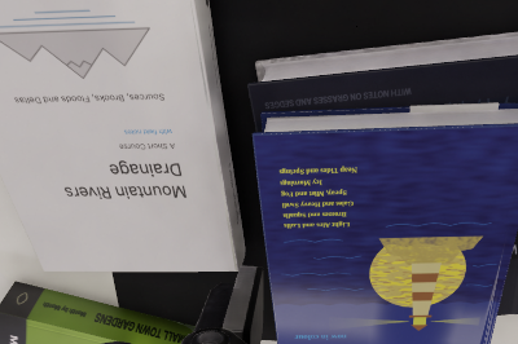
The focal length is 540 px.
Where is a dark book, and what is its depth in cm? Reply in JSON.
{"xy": [323, 78], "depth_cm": 35.7}
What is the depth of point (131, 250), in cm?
46.8
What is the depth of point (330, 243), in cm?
39.7
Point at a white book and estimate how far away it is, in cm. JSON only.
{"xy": [95, 192], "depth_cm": 43.2}
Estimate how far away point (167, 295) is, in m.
0.557
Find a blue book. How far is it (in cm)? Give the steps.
Position in the image: (373, 220)
Opposite edges: (266, 253), (514, 244)
Size in pixels = √((514 - 266)² + (253 - 244)²) = 248 px
Actual size ≈ 18.1 cm
Distance from the camera = focal length · actual size / size in pixels = 540 · 18.1 / 248 = 39.4 cm
